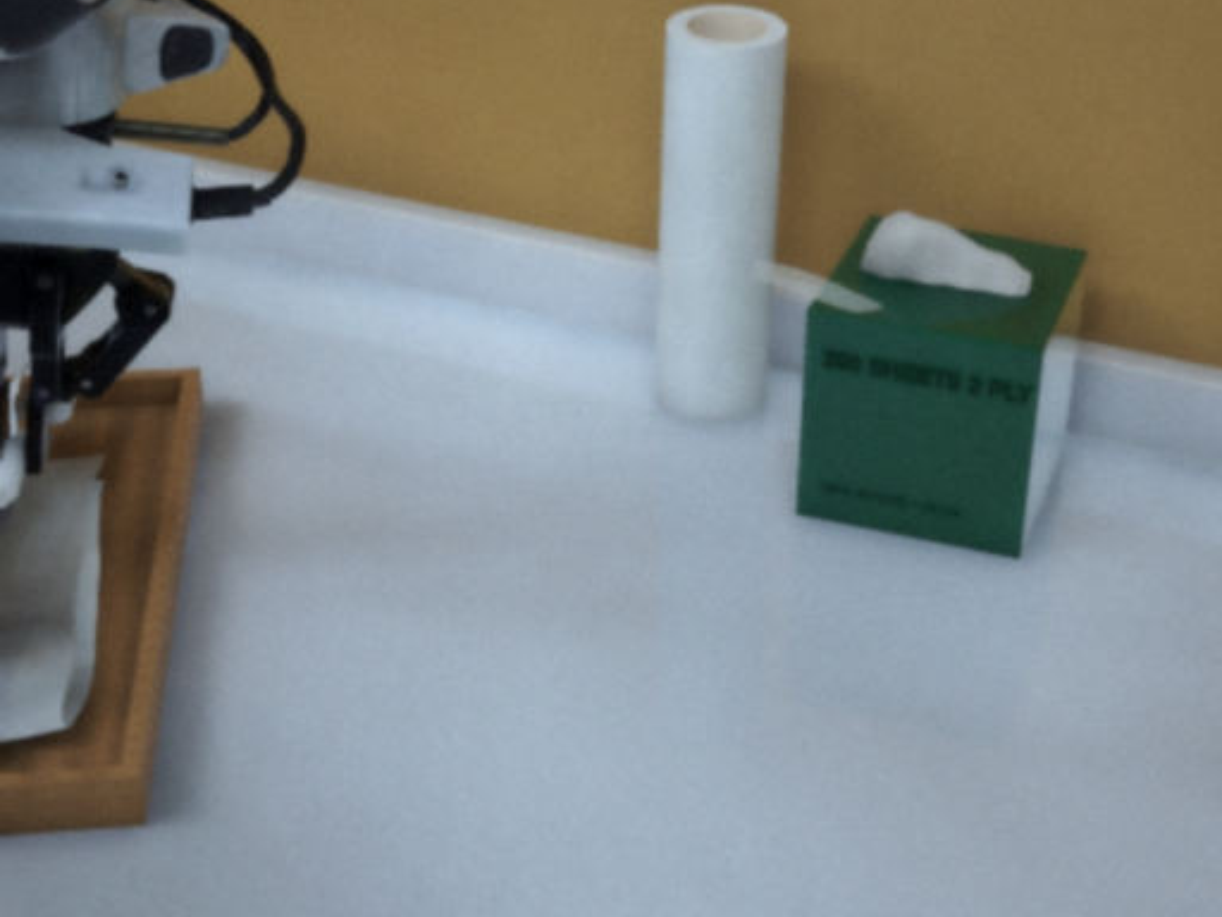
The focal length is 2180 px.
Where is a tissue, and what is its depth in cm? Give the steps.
Location: (924, 242)
Edge pixels: (868, 241), (1018, 262)
Apparent size = √((1018 - 868)² + (262 - 241)²) = 151 px
True size ≈ 7.3 cm
Depth = focal length × true size / apparent size = 2180 × 7.3 / 151 = 105.4 cm
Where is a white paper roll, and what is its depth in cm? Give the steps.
Location: (719, 144)
Edge pixels: (707, 422), (728, 4)
Apparent size = √((728 - 707)² + (422 - 4)²) = 419 px
True size ≈ 22.2 cm
Depth = focal length × true size / apparent size = 2180 × 22.2 / 419 = 115.5 cm
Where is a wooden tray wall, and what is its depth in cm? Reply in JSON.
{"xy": [168, 531], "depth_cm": 101.8}
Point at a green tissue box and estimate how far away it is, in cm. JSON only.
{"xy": [994, 383], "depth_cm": 102.2}
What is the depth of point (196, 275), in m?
1.30
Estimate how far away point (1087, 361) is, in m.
1.15
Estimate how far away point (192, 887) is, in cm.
84.9
